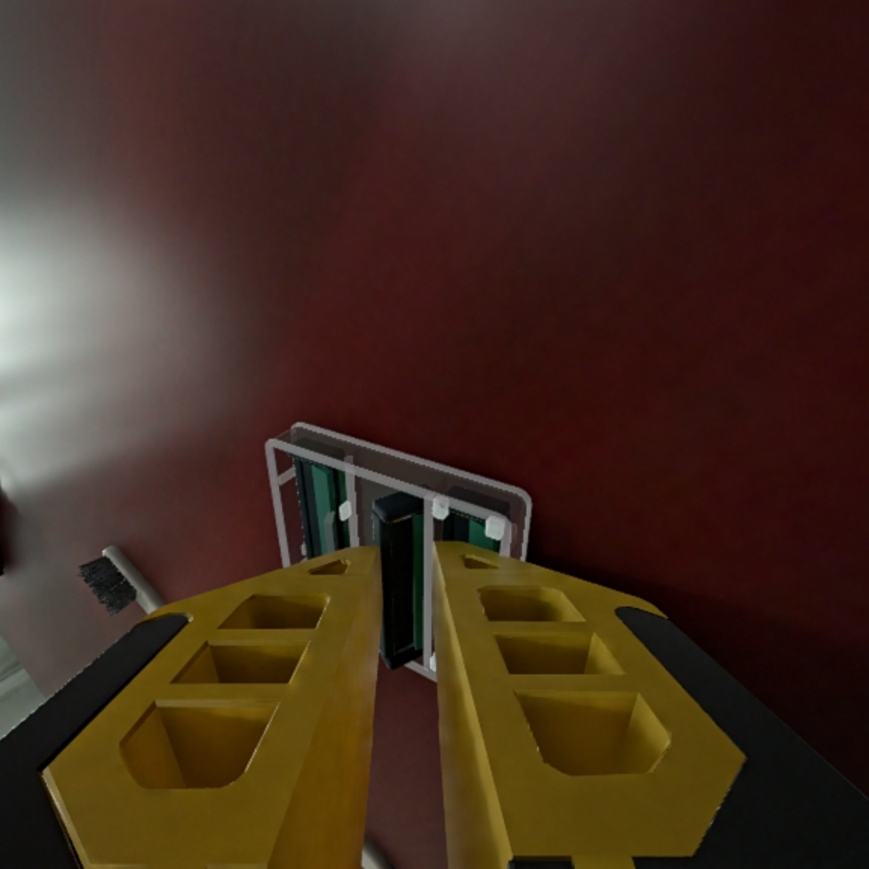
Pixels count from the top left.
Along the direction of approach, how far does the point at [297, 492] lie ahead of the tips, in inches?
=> Estimated 0.7 in.
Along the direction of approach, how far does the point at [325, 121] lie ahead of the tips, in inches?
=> Estimated 0.9 in.
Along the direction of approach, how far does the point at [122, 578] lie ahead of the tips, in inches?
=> Estimated 3.4 in.
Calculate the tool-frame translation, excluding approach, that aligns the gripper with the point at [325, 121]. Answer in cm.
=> In the gripper's own frame, pointing the fingers straight at the point at [325, 121] calls for a shift of 1.3 cm to the left and 7.1 cm up.
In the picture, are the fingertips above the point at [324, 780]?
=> Yes.
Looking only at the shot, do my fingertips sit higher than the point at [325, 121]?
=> No.
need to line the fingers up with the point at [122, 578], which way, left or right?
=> That's left.
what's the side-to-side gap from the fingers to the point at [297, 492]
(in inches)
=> 0.9 in to the left to line up with the point at [297, 492].
